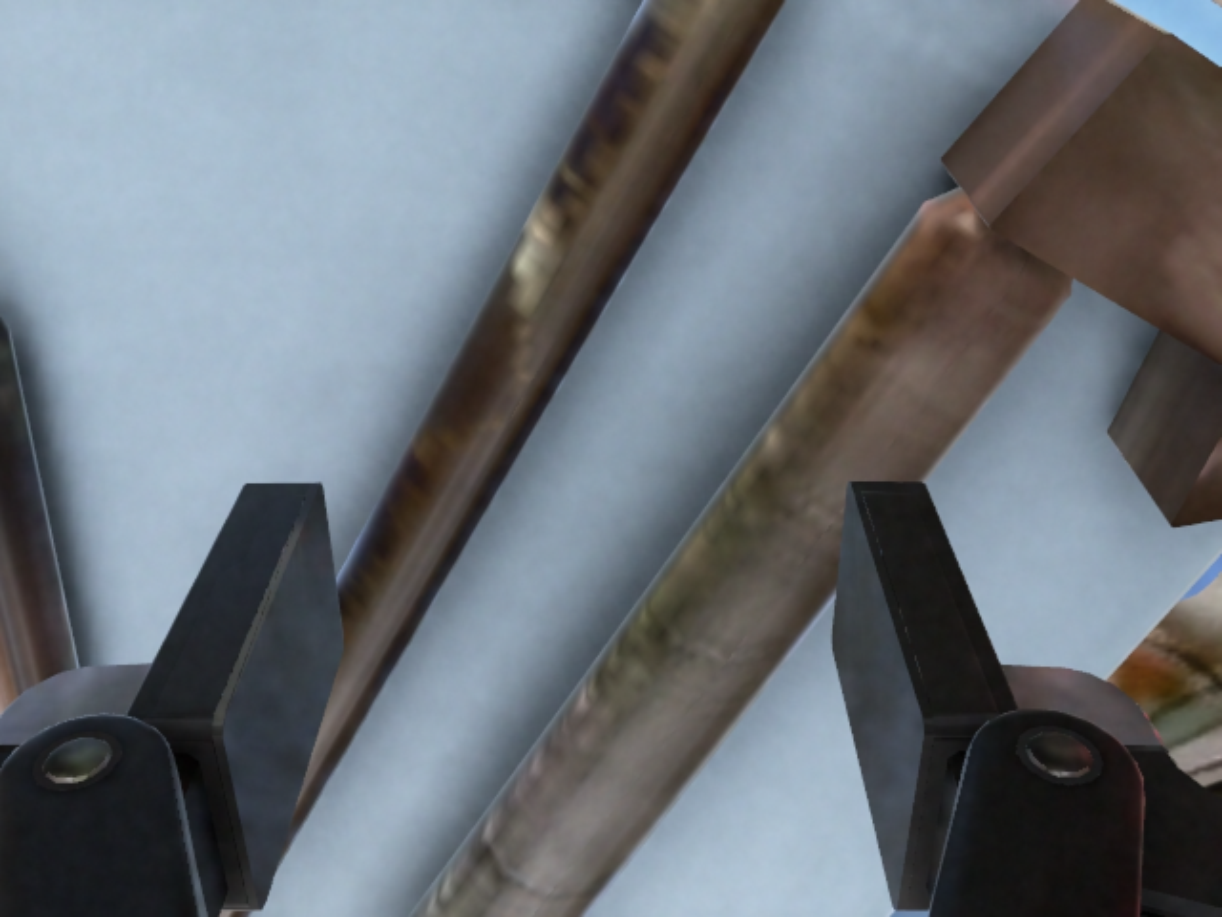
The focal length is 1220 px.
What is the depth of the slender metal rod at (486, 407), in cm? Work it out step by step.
True size ≈ 1.5 cm
Endpoints: (441, 381), (532, 435)
Size in the image = √((532 - 441)² + (435 - 381)²) = 106 px
Distance = focal length · true size / size in the image = 1220 · 1.5 / 106 = 17.3 cm
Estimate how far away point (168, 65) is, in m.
0.156
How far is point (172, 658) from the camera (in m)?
0.101
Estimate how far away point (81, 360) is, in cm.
17.7
